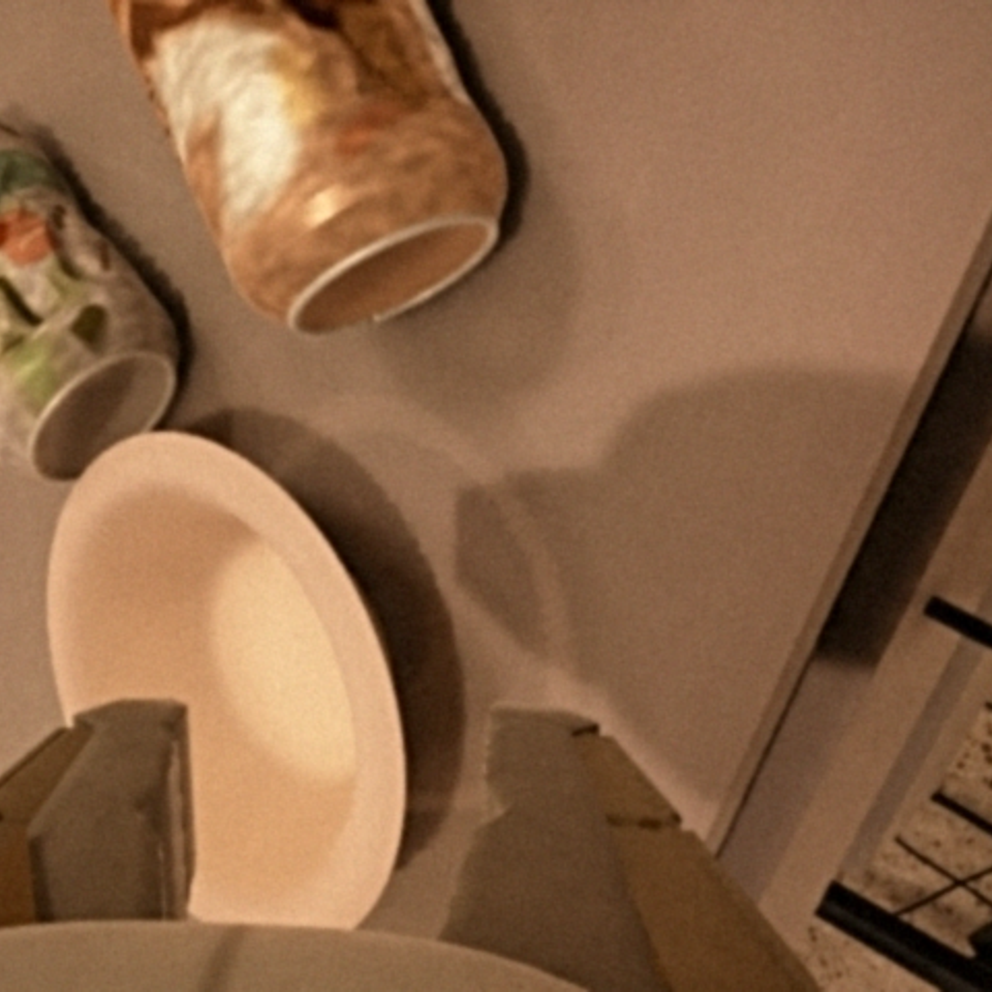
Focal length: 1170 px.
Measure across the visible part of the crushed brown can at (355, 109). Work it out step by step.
Physical size: about 6.2 cm
Edge pixels: (189, 185), (454, 65)
Size in pixels = sqrt((454 - 189)^2 + (185 - 65)^2) = 291 px
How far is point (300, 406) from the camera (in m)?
0.326
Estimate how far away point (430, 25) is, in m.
0.250
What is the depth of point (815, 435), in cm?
23.1
